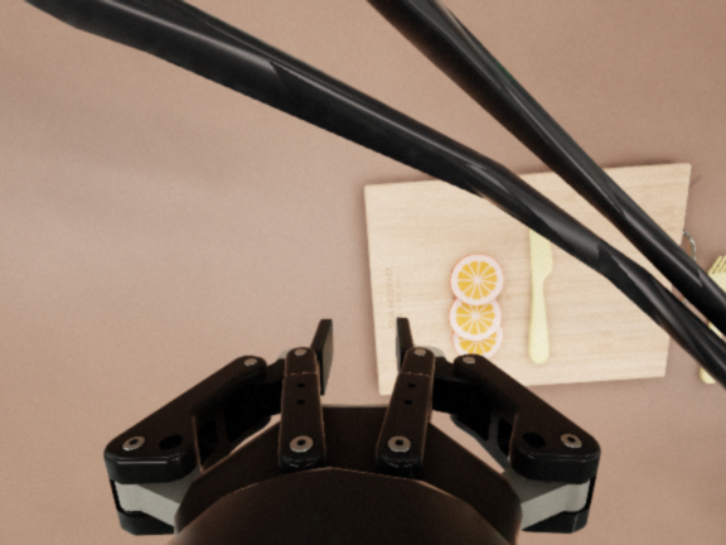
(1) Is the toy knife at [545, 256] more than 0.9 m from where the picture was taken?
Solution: nope
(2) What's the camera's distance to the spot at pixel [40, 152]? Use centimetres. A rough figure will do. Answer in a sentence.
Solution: From the viewpoint of this photo, the spot at pixel [40, 152] is 41 cm away.
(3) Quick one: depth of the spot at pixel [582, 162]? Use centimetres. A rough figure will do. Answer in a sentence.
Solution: The depth of the spot at pixel [582, 162] is 6 cm.
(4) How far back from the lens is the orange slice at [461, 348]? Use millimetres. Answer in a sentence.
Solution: The estimated depth of the orange slice at [461, 348] from the camera is 420 mm.
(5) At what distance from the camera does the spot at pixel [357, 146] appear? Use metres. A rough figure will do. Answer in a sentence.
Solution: The estimated depth of the spot at pixel [357, 146] from the camera is 0.39 m.
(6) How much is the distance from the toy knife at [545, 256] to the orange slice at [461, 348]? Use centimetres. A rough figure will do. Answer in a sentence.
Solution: Measured in 3D, the distance from the toy knife at [545, 256] to the orange slice at [461, 348] is 13 cm.
